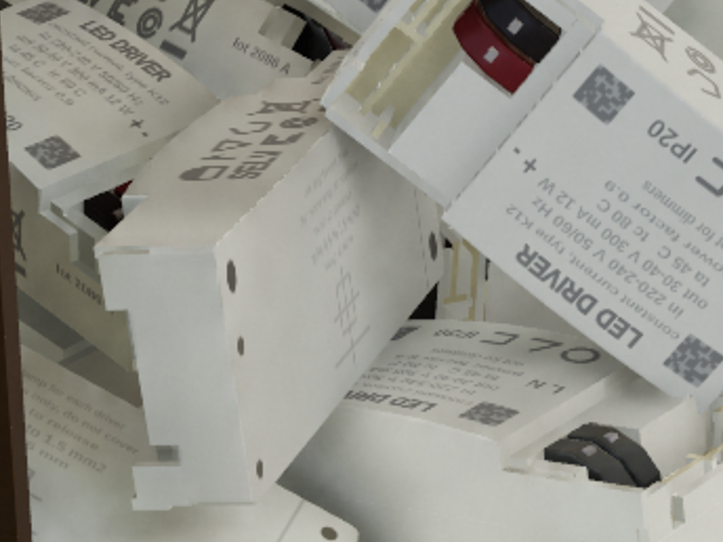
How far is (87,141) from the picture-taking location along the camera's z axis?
0.584m

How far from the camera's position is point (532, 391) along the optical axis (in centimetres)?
54.0

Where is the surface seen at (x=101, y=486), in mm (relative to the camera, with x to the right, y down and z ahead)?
(-36, 30, 530)

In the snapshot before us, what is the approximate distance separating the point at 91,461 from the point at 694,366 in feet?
0.279

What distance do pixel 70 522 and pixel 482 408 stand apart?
59 mm

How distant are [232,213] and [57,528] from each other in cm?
5.0

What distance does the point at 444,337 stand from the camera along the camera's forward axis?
0.564 m

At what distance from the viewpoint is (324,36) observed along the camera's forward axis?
1.976 ft

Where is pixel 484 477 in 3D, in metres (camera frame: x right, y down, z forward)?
(0.017, 0.028, 0.529)

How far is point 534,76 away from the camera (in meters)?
0.531

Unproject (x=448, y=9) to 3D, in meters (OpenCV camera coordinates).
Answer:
(0.012, -0.036, 0.536)

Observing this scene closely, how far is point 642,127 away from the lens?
0.527 metres

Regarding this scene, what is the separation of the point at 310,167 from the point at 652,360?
0.182 ft

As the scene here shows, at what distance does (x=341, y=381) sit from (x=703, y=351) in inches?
1.99

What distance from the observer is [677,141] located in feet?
1.726

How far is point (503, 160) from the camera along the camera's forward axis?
53.3cm

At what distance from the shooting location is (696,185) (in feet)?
1.733
